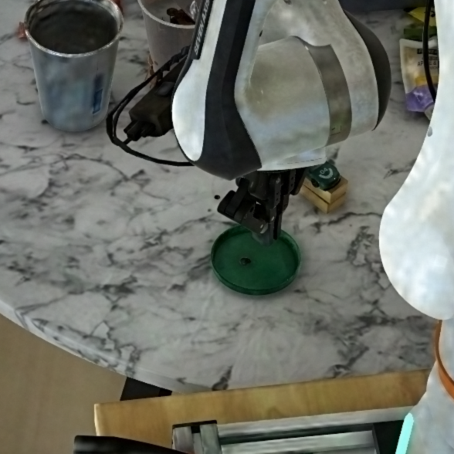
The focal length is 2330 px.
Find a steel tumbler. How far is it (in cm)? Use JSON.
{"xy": [82, 86], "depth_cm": 225.9}
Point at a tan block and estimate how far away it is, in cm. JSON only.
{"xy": [311, 196], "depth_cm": 226.6}
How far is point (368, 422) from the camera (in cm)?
198.5
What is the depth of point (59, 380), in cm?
304.9
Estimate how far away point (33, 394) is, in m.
3.032
